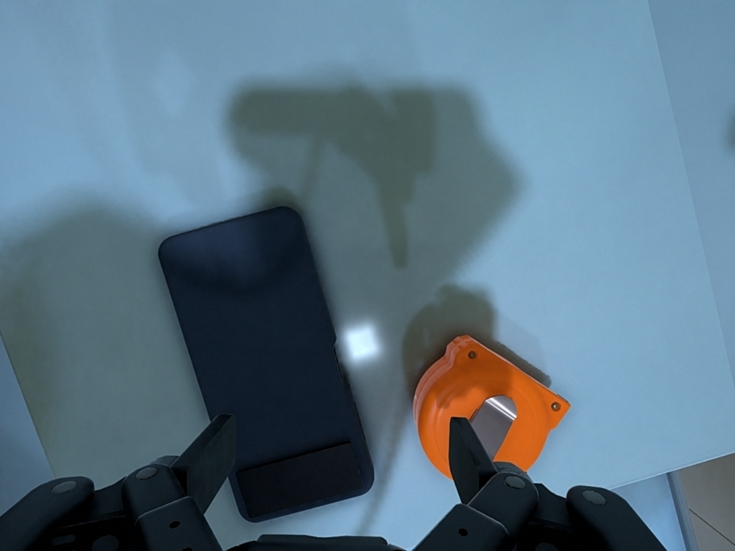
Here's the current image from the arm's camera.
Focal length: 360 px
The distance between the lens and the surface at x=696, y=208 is 9.0 in.
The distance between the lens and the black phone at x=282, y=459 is 7.8 in.
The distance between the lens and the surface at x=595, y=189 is 7.9 in.
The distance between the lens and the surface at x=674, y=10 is 8.7 in.
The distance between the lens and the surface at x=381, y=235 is 8.0 in.
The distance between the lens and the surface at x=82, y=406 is 8.2 in.
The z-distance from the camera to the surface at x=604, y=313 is 8.1 in.
